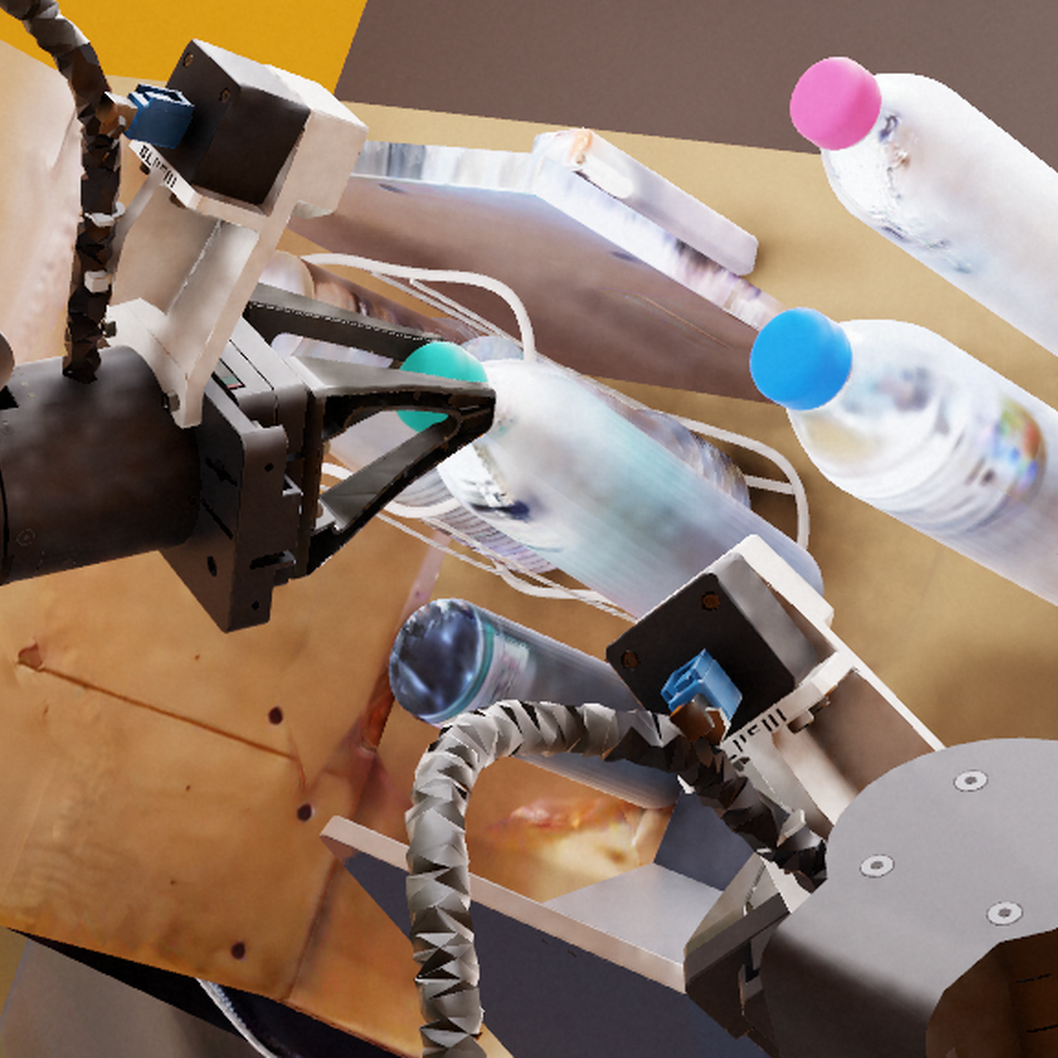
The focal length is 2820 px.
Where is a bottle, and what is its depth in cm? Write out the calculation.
Pixel: (919, 414)
Endpoints: (959, 552), (1048, 406)
Size in the image = sqrt((1048 - 959)^2 + (552 - 406)^2) = 171 px
Physical size: about 5.4 cm
Depth = focal length * physical size / size in the image = 2820 * 5.4 / 171 = 89.1 cm
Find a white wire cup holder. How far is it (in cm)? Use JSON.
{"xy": [458, 278], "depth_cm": 99.1}
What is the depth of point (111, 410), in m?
0.74
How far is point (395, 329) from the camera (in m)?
0.82
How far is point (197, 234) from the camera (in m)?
0.74
